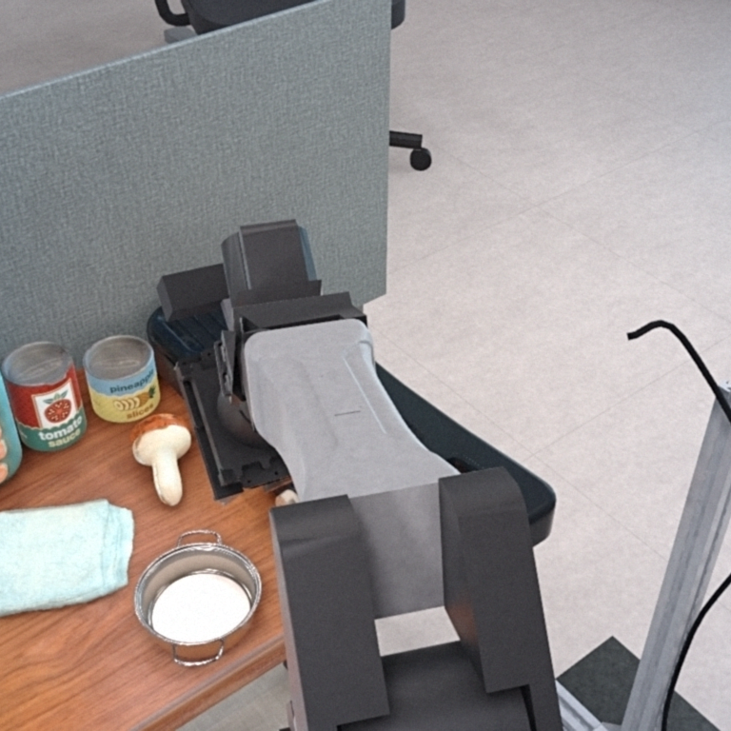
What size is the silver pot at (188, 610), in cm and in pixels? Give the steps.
True span ≈ 9.8 cm
Edge pixels: (155, 641), (243, 553)
Span in the image = √((243 − 155)² + (641 − 553)²) = 124 px
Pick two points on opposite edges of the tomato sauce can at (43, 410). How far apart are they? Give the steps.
True span ≈ 6.1 cm
Edge pixels: (15, 417), (81, 402)
Span in the image = √((81 − 15)² + (417 − 402)²) = 68 px
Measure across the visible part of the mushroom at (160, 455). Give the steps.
True span ≈ 7.8 cm
Edge pixels: (160, 414), (160, 498)
Span in the image = 498 − 414 = 84 px
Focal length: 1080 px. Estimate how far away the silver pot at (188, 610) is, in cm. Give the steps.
Depth = focal length × true span ÷ span in the image = 1080 × 9.8 ÷ 124 = 85.4 cm
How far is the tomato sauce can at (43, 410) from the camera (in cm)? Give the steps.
Depth = focal length × true span ÷ span in the image = 1080 × 6.1 ÷ 68 = 96.9 cm
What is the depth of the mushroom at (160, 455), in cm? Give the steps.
Depth = focal length × true span ÷ span in the image = 1080 × 7.8 ÷ 84 = 100.3 cm
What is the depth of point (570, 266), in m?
2.42
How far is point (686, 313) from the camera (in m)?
2.29
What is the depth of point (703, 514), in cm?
60.9
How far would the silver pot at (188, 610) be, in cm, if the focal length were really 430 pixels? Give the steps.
Depth = focal length × true span ÷ span in the image = 430 × 9.8 ÷ 124 = 34.0 cm
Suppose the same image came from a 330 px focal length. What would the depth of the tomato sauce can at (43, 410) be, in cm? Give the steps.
Depth = focal length × true span ÷ span in the image = 330 × 6.1 ÷ 68 = 29.6 cm
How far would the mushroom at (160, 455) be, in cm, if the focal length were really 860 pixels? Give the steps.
Depth = focal length × true span ÷ span in the image = 860 × 7.8 ÷ 84 = 79.9 cm
